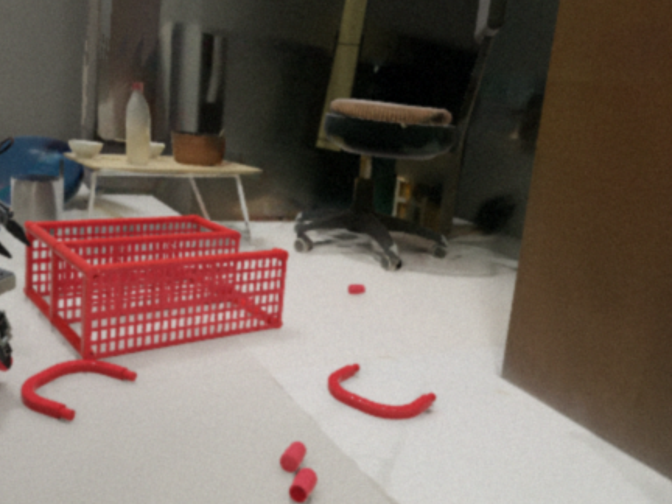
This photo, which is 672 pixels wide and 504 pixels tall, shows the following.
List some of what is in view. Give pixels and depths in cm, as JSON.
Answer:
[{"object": "low folding table", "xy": [178, 170], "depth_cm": 185.9}, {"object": "red plastic rack", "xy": [147, 268], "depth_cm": 113.7}, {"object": "red curved handle", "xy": [405, 409], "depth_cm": 105.0}, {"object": "office chair", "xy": [366, 133], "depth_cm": 193.0}, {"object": "translucent bottle", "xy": [134, 111], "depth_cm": 177.4}]

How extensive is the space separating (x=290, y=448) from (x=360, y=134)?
49.39 inches

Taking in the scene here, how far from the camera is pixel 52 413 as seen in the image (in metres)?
0.902

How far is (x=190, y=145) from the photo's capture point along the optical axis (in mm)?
1965

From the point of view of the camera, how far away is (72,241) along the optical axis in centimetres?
122.3

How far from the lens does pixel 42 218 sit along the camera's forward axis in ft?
6.334

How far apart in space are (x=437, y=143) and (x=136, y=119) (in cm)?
93.8

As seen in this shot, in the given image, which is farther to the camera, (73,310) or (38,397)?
(73,310)

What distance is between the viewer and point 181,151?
1.981m

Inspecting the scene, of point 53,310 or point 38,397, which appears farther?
point 53,310

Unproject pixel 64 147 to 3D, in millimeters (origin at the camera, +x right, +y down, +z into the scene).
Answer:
(-1089, -421, 2357)

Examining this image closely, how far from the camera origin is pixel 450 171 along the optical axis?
258.8cm

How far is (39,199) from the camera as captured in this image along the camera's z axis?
1.908 meters

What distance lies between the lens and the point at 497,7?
1825 millimetres

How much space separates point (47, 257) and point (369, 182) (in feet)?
3.808

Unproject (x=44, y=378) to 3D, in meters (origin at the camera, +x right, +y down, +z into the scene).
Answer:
(-0.484, 0.209, 0.991)

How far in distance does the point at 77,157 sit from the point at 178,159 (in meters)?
0.322
